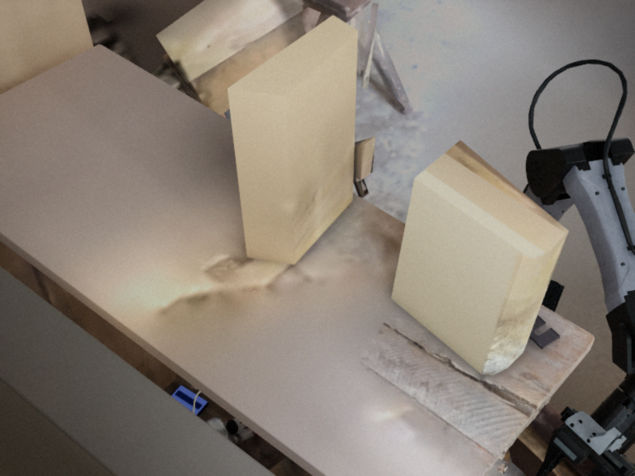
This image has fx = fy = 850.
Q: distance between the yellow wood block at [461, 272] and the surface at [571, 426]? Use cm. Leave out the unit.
25.1

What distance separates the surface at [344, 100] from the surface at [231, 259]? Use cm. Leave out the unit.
23.9

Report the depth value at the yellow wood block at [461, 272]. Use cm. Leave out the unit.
85.0

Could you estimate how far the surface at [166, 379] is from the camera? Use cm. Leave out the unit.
205.7

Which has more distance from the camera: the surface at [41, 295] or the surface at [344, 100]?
surface at [41, 295]

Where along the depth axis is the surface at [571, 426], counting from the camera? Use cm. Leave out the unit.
95.6

